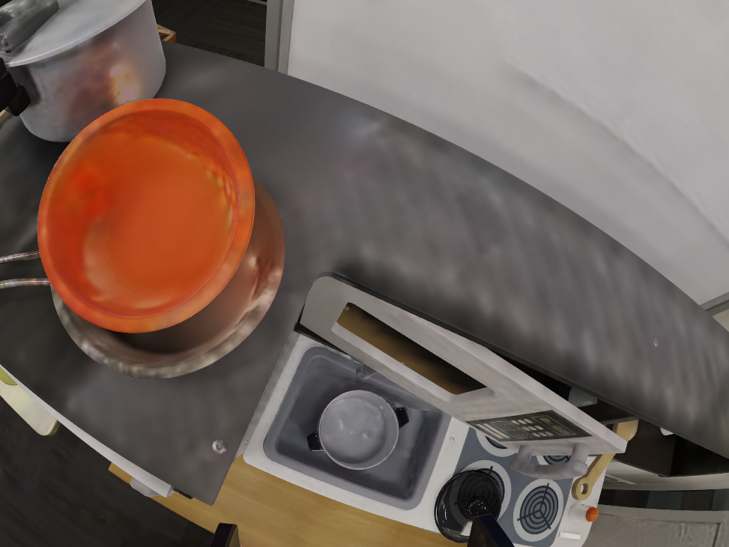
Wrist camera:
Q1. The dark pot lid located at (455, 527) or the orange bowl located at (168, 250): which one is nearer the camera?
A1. The orange bowl is closer to the camera.

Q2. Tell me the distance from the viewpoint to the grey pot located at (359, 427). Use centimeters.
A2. That's 59.8 centimeters.

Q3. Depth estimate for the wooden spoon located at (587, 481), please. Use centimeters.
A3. Looks like 35.1 centimeters.

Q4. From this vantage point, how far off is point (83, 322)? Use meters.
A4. Close to 0.152 meters.

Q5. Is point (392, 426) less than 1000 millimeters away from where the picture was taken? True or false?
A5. True.

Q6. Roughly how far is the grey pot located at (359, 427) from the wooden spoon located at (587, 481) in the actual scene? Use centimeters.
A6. About 36.8 centimeters, straight-line.

